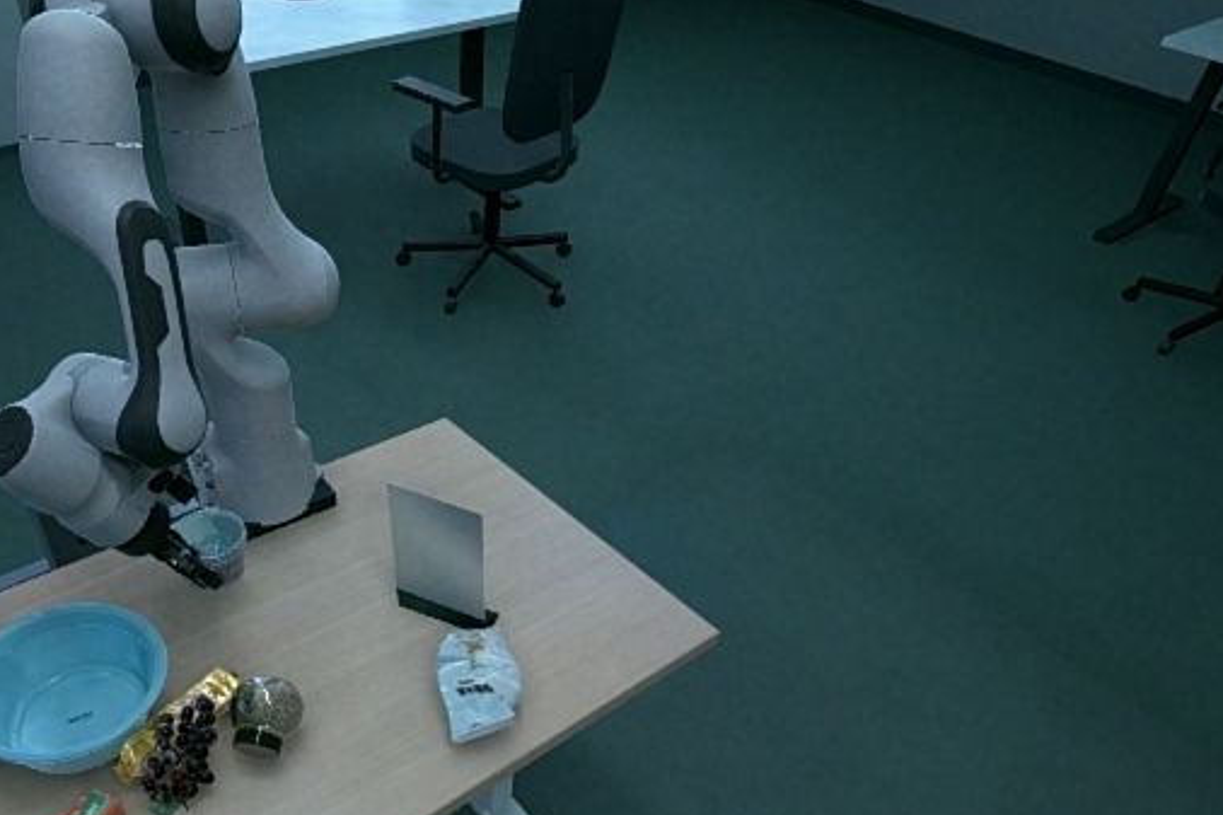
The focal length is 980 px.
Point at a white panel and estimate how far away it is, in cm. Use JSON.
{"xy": [433, 545], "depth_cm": 123.5}
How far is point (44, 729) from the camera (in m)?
1.145
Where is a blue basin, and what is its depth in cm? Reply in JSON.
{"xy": [25, 678], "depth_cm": 117.1}
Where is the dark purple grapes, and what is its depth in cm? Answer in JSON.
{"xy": [199, 743], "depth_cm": 108.7}
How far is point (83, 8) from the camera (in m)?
0.917
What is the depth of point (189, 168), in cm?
107.6
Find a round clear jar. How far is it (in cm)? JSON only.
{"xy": [274, 704], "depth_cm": 109.5}
